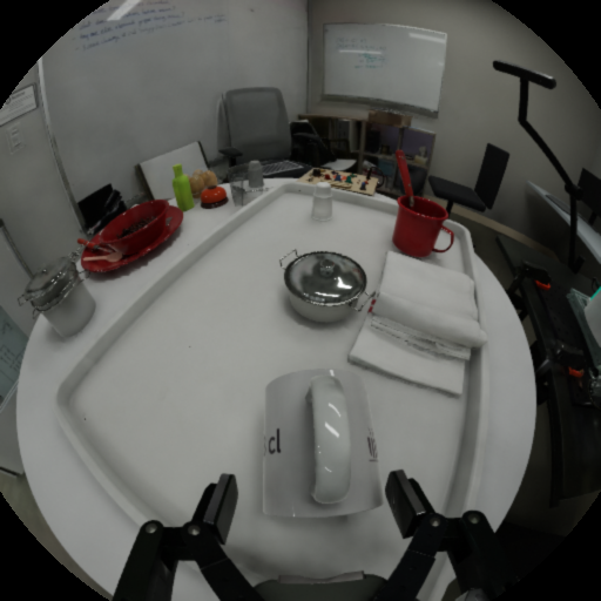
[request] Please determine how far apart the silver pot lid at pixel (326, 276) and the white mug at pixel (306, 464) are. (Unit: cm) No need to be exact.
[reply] 20 centimeters
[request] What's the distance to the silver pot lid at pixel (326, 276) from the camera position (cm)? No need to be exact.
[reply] Estimated at 28 centimeters.
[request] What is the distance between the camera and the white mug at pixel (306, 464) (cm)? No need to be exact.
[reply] 12 centimeters.
